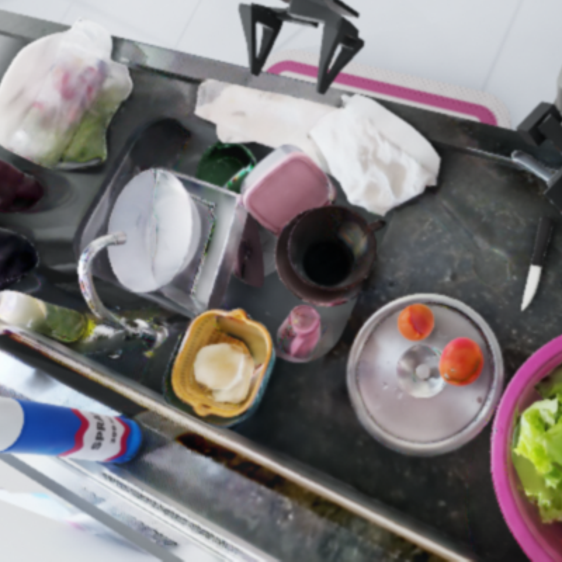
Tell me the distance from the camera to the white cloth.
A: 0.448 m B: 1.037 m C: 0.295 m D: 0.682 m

B

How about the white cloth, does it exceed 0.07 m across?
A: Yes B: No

A

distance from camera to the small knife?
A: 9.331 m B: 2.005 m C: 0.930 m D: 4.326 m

C

